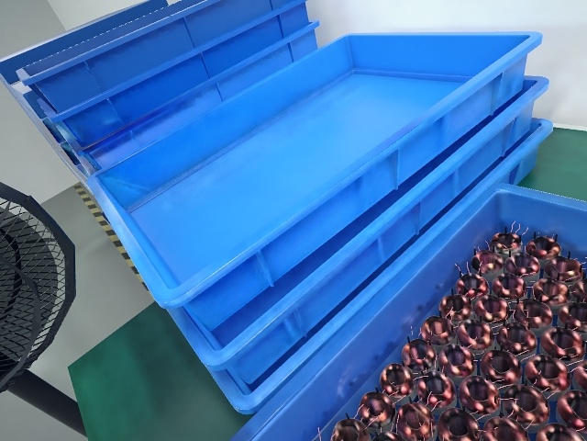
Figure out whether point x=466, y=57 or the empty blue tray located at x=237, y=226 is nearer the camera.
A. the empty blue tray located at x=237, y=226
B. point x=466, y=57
A
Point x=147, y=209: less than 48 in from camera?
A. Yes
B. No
A
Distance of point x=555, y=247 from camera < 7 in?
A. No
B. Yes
A
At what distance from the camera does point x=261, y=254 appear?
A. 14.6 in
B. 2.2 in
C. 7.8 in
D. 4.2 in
A
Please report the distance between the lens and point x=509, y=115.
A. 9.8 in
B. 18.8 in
B
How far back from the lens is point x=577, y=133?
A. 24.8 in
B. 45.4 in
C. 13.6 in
A
